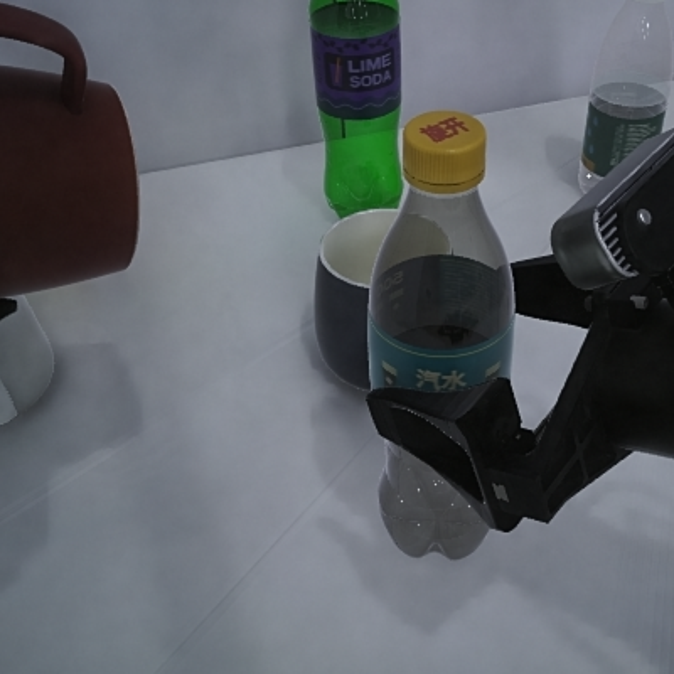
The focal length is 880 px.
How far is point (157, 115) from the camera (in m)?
0.722
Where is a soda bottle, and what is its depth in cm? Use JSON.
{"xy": [432, 310], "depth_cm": 34.1}
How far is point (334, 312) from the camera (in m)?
0.516
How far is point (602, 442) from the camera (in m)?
0.320
